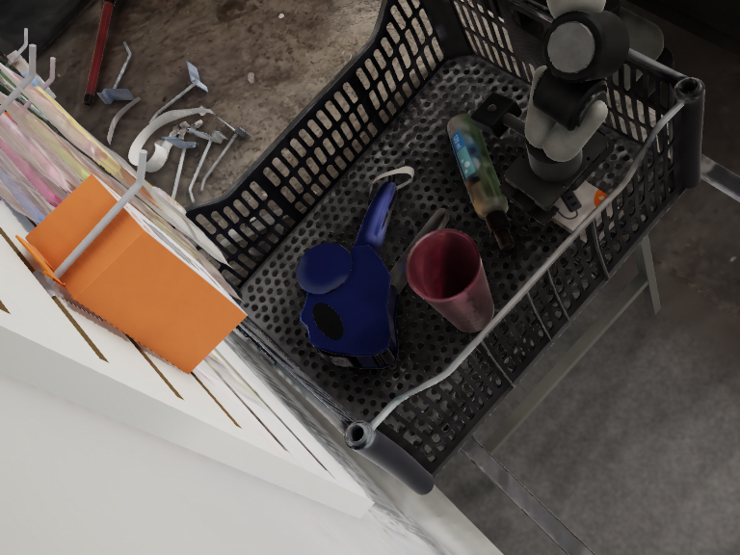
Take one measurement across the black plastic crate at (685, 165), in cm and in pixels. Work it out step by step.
True size ≈ 41.2 cm
Edge pixels: (323, 87), (580, 312)
Size in the image = √((580 − 323)² + (312 − 87)²) = 342 px
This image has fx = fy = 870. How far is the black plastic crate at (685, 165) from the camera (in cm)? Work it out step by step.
Distance = focal length × true size ÷ size in the image = 870 × 41.2 ÷ 342 = 104.8 cm
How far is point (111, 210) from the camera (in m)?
0.509
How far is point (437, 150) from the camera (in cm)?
113.4
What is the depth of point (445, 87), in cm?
117.0
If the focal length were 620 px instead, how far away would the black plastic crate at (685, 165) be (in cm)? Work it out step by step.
Distance = focal length × true size ÷ size in the image = 620 × 41.2 ÷ 342 = 74.7 cm
